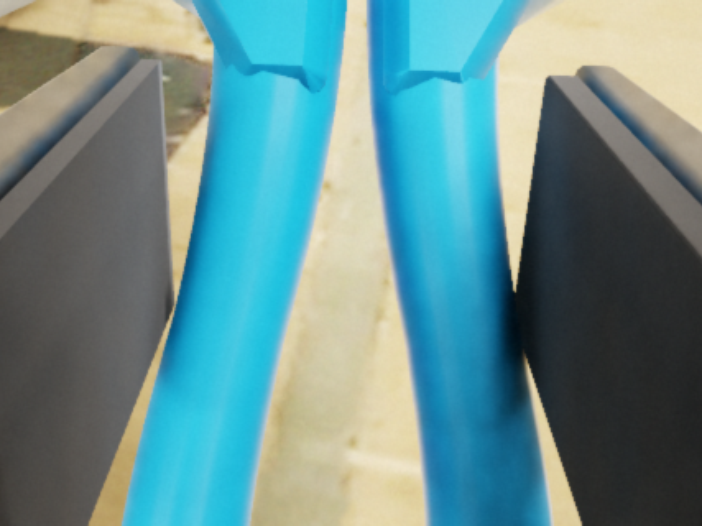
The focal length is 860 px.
How far from the camera would you say the blue handled pliers seen at x=457, y=186 is?
It's 8.8 cm away.
I'd like the distance from the camera to the spot at pixel x=630, y=22.
Its depth is about 19.3 cm.
what is distance of the spot at pixel x=137, y=86 to the camera
Roughly 7.7 cm.
